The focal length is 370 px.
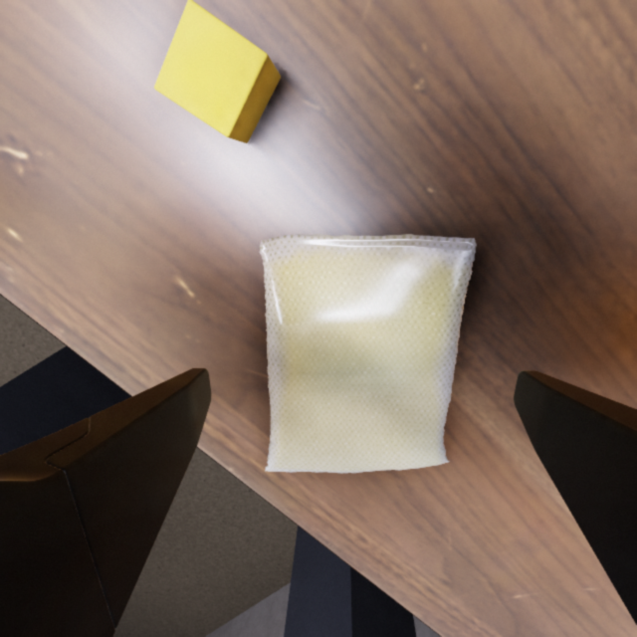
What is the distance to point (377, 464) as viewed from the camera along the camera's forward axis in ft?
0.542

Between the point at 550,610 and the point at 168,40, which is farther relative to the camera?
the point at 550,610

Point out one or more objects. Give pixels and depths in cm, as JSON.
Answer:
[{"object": "yellow block", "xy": [208, 91], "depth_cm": 10.7}]

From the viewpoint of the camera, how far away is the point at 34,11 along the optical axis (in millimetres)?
124

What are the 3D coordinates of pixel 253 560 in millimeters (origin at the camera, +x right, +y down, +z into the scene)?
(-256, 953, 1470)

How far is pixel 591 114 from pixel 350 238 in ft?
0.292

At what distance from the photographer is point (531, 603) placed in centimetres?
21.1

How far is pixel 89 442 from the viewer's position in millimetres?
64

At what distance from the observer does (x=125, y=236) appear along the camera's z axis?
149 millimetres

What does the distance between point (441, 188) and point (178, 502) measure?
5.074ft

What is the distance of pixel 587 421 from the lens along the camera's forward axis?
77mm

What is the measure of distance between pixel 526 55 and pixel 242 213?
0.354 feet

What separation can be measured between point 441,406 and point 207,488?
140.2cm

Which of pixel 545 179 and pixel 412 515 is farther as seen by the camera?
pixel 412 515

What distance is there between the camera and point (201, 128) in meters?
0.133

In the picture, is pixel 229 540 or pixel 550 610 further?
pixel 229 540

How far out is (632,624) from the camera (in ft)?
0.695

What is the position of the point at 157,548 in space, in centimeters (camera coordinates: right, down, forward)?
(-63.5, 91.0, 147.8)
